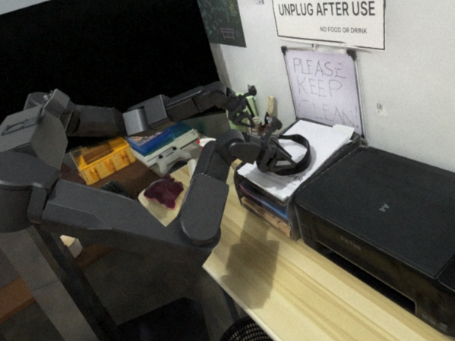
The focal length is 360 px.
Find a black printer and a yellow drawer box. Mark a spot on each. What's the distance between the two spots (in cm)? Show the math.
Black printer: pixel (406, 222), depth ~ 81.1 cm
Yellow drawer box: pixel (85, 160), depth ~ 171.2 cm
Difference in the image plane ~ 107.9 cm
Depth difference = 171.2 - 81.1 = 90.1 cm
Total distance = sqrt(difference in the image plane**2 + depth difference**2) = sqrt(107.9**2 + 90.1**2) = 140.6 cm
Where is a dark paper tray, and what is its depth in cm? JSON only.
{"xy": [356, 136], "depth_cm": 113.5}
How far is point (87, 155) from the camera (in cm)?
171.0
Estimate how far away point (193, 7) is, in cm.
140.6
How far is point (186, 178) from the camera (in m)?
1.481
